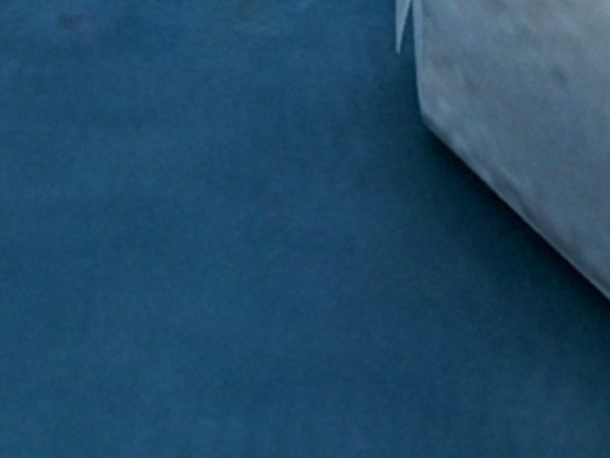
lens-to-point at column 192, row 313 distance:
152 millimeters
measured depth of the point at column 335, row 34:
194 millimeters
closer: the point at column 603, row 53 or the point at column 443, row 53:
the point at column 603, row 53
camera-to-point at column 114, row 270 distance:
158 millimeters
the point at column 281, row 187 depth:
169 millimeters
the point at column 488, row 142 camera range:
158 millimeters
